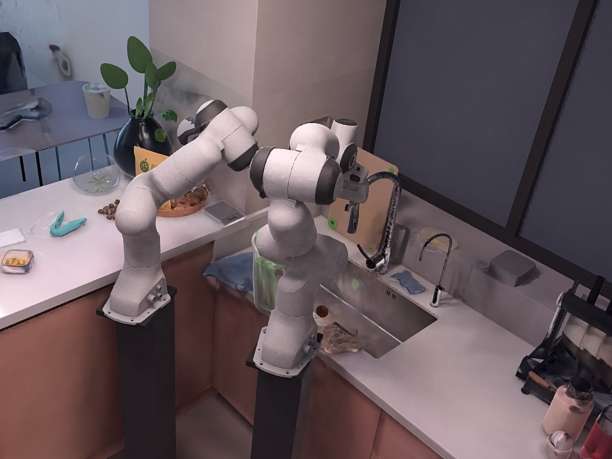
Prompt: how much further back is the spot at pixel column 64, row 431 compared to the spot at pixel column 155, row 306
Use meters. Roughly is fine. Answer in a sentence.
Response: The depth of the spot at pixel column 64, row 431 exceeds that of the spot at pixel column 155, row 306 by 0.4 meters.

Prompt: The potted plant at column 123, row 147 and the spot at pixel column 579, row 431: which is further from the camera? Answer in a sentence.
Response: Out of the potted plant at column 123, row 147 and the spot at pixel column 579, row 431, the one further from the camera is the potted plant at column 123, row 147.

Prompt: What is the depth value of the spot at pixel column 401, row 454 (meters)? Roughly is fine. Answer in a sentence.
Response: Seen from the camera, the spot at pixel column 401, row 454 lies at a depth of 2.1 meters.

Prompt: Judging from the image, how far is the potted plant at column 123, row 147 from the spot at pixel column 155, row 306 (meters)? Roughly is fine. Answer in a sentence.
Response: The estimated distance from the spot at pixel column 155, row 306 to the potted plant at column 123, row 147 is 0.8 meters.

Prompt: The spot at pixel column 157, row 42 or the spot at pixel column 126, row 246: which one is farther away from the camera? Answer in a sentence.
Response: Between the spot at pixel column 157, row 42 and the spot at pixel column 126, row 246, the one lying at greater depth is the spot at pixel column 157, row 42.

